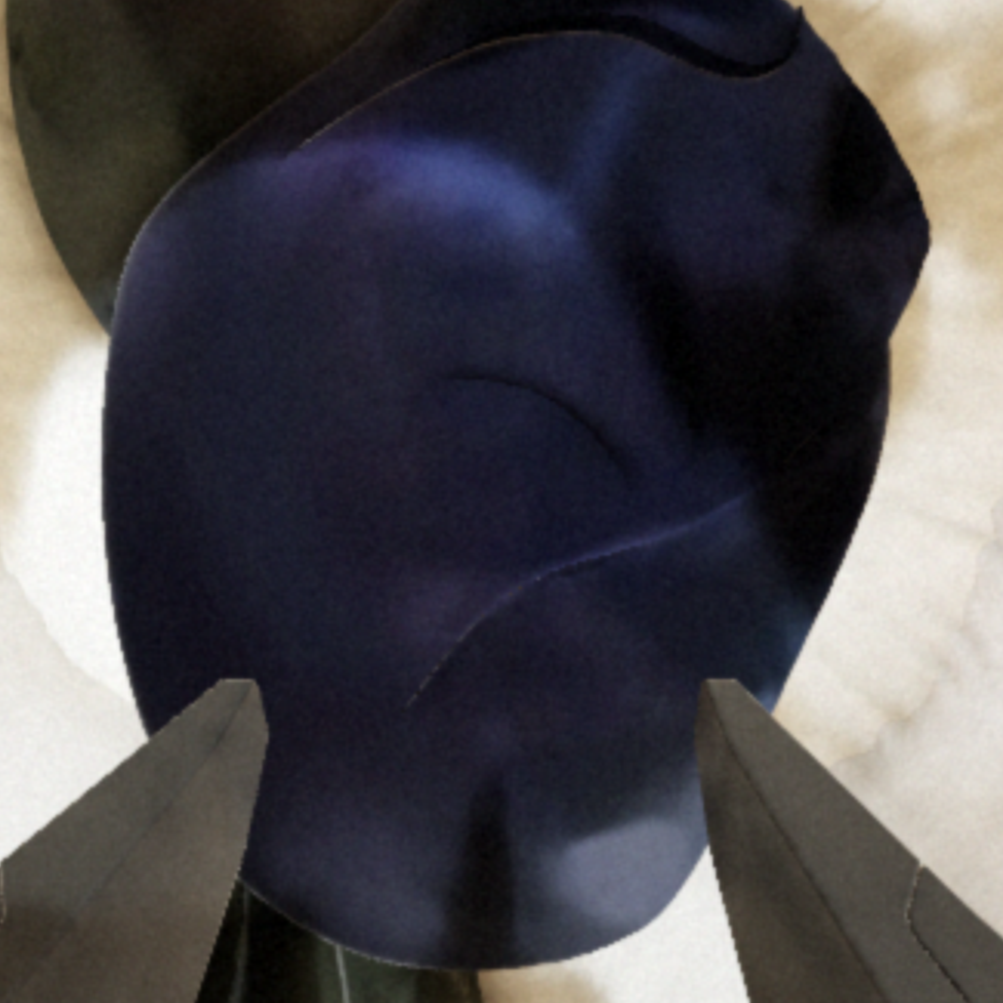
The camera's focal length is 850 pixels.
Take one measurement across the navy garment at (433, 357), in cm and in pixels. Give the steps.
Actual size ~ 22.5 cm
Edge pixels: (145, 222), (848, 552)
Apparent size = sqrt((848 - 145)**2 + (552 - 222)**2) = 777 px
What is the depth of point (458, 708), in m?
0.215
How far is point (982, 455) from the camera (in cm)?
26.5
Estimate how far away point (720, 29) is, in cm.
25.2
